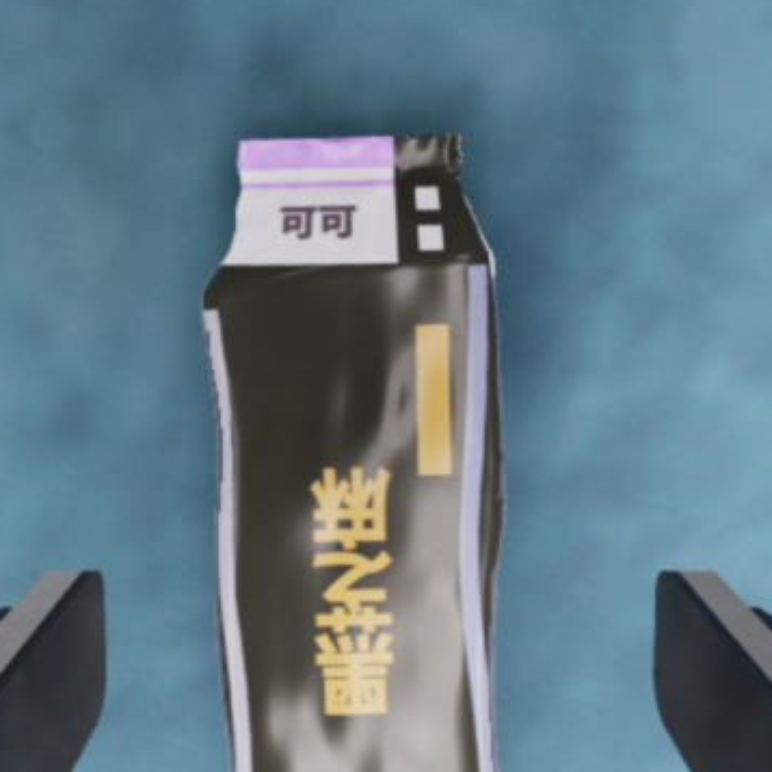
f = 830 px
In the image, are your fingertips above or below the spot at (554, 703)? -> above
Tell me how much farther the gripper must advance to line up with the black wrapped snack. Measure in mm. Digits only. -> 22
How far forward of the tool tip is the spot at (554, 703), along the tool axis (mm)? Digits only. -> 60
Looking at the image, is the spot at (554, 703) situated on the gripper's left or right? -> right
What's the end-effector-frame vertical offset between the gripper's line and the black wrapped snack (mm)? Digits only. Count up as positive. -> +10
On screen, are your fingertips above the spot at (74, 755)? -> yes
